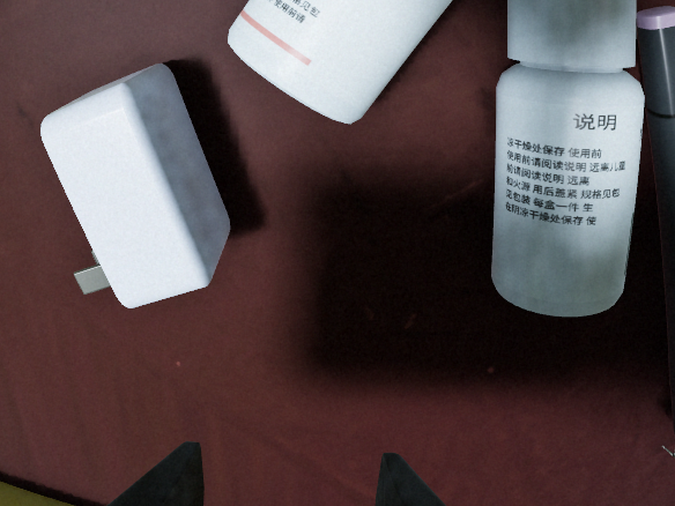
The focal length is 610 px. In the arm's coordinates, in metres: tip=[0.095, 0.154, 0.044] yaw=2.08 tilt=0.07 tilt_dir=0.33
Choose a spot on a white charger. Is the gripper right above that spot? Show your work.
White charger: at (156, 156)
Spot straight below the gripper: (305, 294)
Offset right in the image ≈ -0.030 m
Offset up in the image ≈ 0.049 m
Image right, in the arm's axes = (cos(yaw), sin(yaw)) = (cos(2.08), sin(2.08)) = (-0.487, 0.873)
Image up, in the arm's axes = (-sin(yaw), cos(yaw)) = (-0.873, -0.487)
Move = offset right × image right + offset up × image up = -0.030 × (-0.487, 0.873) + 0.049 × (-0.873, -0.487) = (-0.028, -0.050) m
Goal = tip + move = (0.095, 0.154) + (-0.028, -0.050) = (0.067, 0.104) m
Length of the move = √((-0.028)² + (-0.050)²) = 0.057 m
Lined up (within 0.02 m)? 0.057 ≥ 0.02, so no
